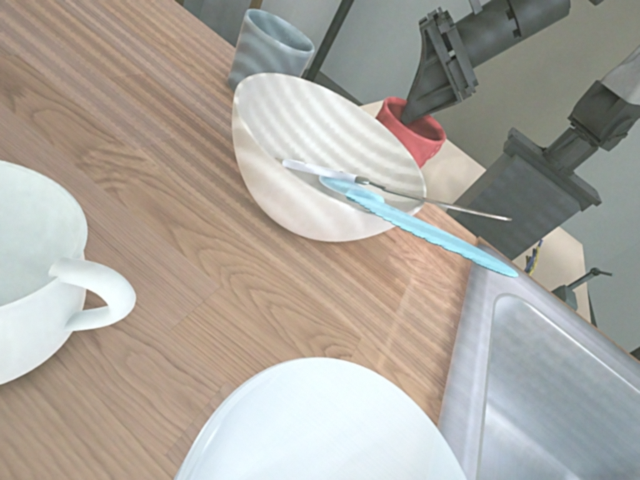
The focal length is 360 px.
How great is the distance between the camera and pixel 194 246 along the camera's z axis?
0.926ft

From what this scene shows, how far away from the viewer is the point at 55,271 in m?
0.144

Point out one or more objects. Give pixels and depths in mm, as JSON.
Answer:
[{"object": "light blue utensil", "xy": [472, 255], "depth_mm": 172}, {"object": "knife", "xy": [310, 169], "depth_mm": 361}]

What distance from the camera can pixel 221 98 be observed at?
0.444 m

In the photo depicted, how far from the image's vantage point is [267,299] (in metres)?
0.283

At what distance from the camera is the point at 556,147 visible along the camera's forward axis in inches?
25.32

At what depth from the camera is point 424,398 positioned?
0.963 feet

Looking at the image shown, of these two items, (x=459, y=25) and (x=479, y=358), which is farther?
(x=459, y=25)

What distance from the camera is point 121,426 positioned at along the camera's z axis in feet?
0.615

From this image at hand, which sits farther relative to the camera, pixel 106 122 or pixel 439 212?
pixel 439 212

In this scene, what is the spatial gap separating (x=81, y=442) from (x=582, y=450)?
63.5cm

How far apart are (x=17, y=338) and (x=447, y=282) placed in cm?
38.4

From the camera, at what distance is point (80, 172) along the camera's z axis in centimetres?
27.7

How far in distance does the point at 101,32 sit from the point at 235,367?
41.3 centimetres

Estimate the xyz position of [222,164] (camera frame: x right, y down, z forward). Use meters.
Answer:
(-0.097, -0.075, 0.363)

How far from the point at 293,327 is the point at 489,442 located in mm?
440

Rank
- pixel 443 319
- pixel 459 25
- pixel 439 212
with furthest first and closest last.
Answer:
pixel 439 212
pixel 459 25
pixel 443 319

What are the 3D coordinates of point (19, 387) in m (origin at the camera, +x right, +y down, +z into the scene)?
(-0.148, 0.073, 0.178)
